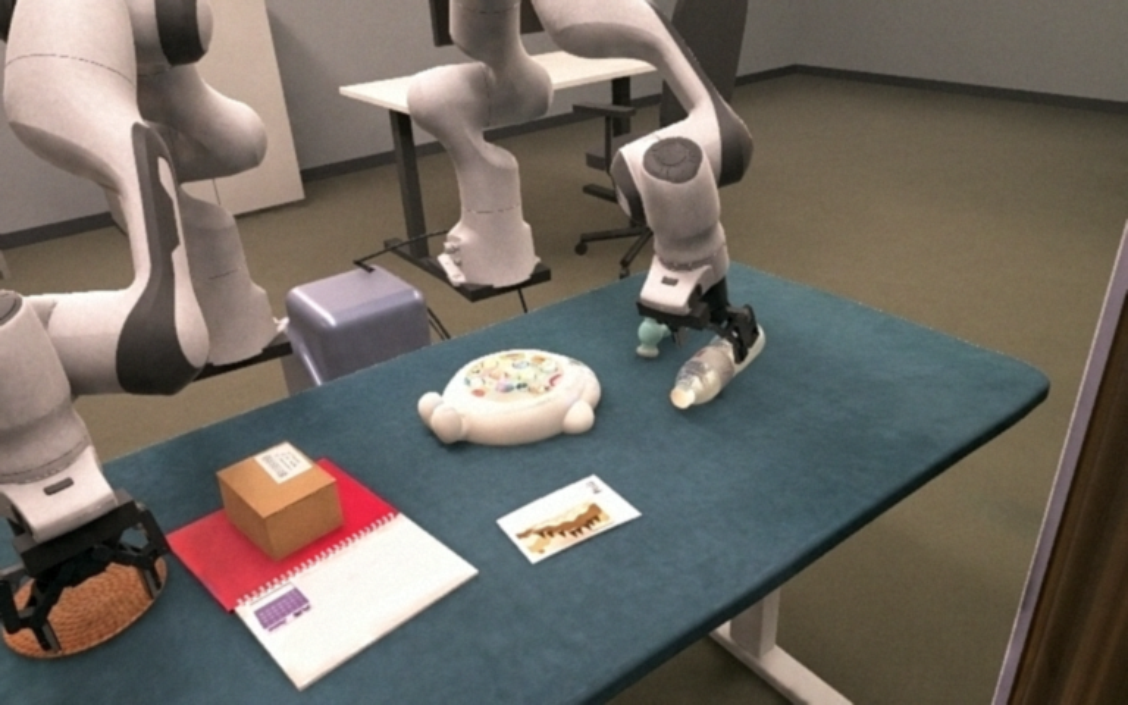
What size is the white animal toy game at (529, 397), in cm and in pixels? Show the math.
Real span ≈ 24.4 cm
Edges: (421, 397), (598, 397)
Span in the image = 598 − 421 = 177 px
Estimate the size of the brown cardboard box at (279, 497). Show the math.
Real span ≈ 12.7 cm
Edges: (233, 524), (325, 472)
Span in the image = √((325 − 233)² + (524 − 472)²) = 106 px
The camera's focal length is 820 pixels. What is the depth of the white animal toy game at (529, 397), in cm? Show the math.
Distance = focal length × real span / span in the image = 820 × 24.4 / 177 = 113.0 cm
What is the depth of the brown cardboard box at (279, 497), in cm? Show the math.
Distance = focal length × real span / span in the image = 820 × 12.7 / 106 = 98.2 cm
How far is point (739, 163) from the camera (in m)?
1.023
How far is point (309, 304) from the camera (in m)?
1.471
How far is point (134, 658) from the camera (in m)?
0.800
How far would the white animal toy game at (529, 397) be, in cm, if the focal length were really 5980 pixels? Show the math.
Distance = focal length × real span / span in the image = 5980 × 24.4 / 177 = 824.4 cm
